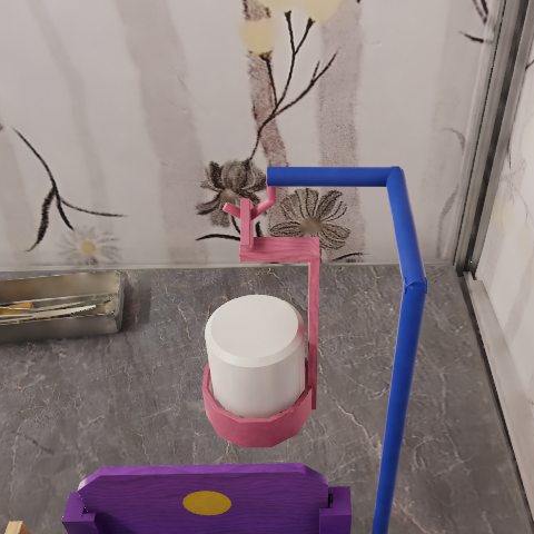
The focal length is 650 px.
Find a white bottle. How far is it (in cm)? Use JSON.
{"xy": [240, 337], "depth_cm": 41.0}
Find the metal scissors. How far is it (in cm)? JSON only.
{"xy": [51, 313], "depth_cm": 72.1}
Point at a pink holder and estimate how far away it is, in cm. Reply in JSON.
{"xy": [287, 249], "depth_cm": 37.3}
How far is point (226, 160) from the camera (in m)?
0.765
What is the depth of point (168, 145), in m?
0.748
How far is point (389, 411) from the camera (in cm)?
33.9
